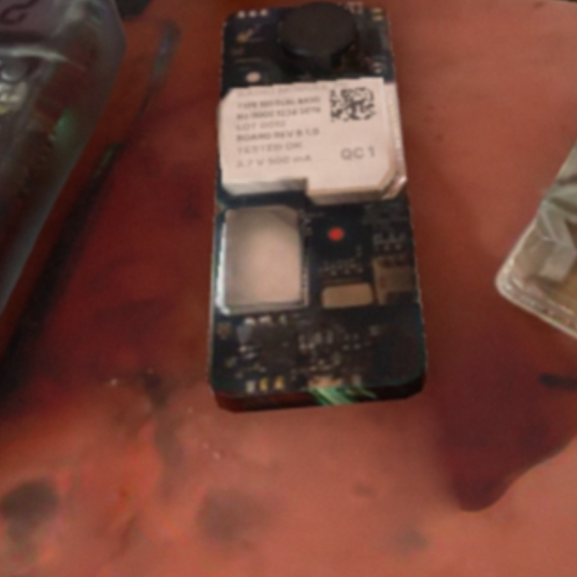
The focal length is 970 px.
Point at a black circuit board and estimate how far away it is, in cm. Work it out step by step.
Pixel: (282, 264)
Opposite edges: (215, 212), (407, 196)
Size in the image = sqrt((407 - 215)**2 + (212 - 196)**2) = 193 px
Real size ~ 4.5 cm
Distance from the camera = focal length * real size / size in the image = 970 * 4.5 / 193 = 22.6 cm
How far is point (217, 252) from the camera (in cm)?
21.7
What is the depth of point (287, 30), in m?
0.248
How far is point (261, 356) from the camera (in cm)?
20.0
